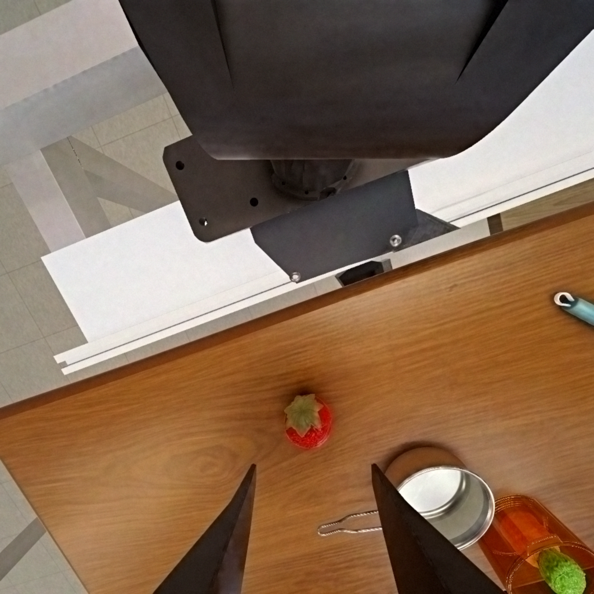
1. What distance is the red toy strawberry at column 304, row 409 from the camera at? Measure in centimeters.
Close to 17.4 centimeters.
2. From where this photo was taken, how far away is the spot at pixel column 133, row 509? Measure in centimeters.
Roughly 22.2 centimeters from the viewpoint.
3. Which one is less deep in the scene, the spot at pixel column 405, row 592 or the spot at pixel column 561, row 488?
Pretty sure it's the spot at pixel column 405, row 592.
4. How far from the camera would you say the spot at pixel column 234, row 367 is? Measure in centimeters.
I'd estimate 19.6 centimeters.
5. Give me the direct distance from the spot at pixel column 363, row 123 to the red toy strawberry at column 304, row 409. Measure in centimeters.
~18.3 centimeters
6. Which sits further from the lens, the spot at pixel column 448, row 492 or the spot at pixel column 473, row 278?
It's the spot at pixel column 448, row 492.
